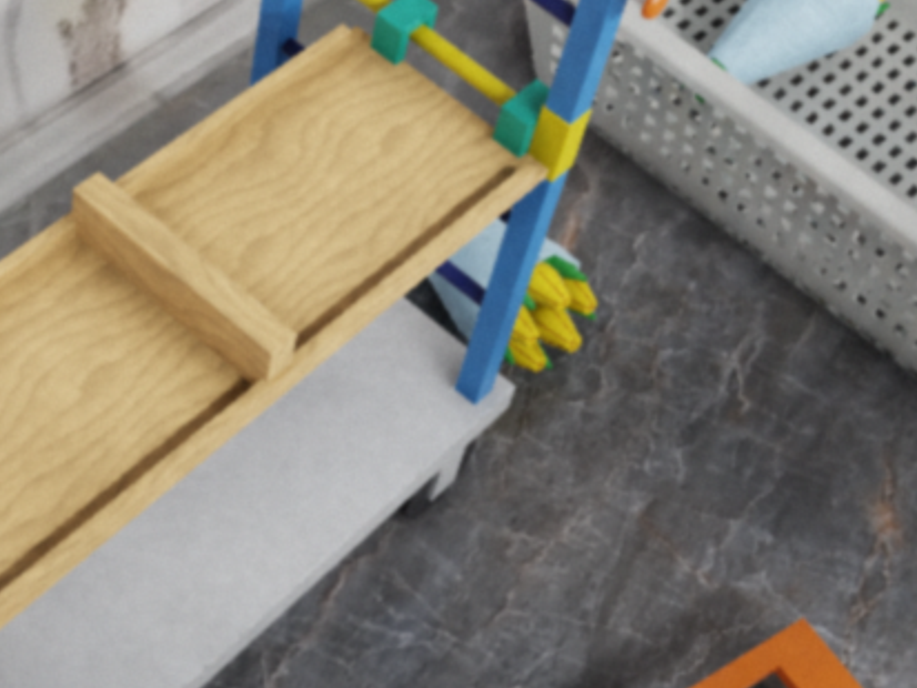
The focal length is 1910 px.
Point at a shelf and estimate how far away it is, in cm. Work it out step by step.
Pixel: (183, 349)
Endpoints: (81, 184), (267, 408)
Size in pixels = √((267 − 81)² + (408 − 184)²) = 291 px
Real size ≈ 8.1 cm
Distance from the camera = focal length × real size ÷ size in pixels = 1910 × 8.1 ÷ 291 = 53.2 cm
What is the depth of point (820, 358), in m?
0.810
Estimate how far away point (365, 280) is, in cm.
54.9
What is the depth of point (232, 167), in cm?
56.6
